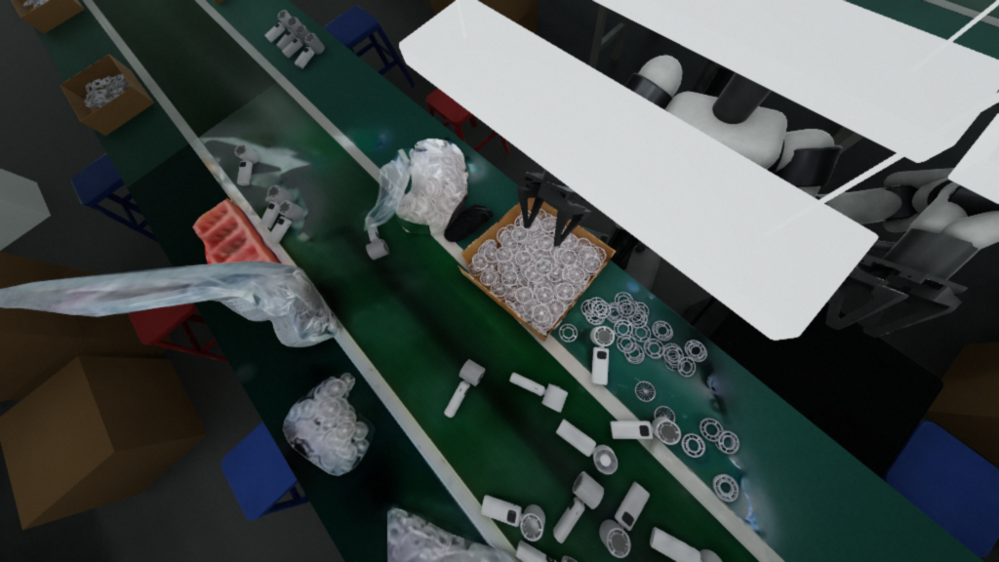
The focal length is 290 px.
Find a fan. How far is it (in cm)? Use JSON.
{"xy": [532, 518], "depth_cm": 68.5}
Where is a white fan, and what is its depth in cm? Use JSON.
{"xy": [602, 335], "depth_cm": 78.8}
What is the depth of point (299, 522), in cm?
143.4
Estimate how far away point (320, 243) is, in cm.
104.0
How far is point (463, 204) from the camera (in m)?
1.01
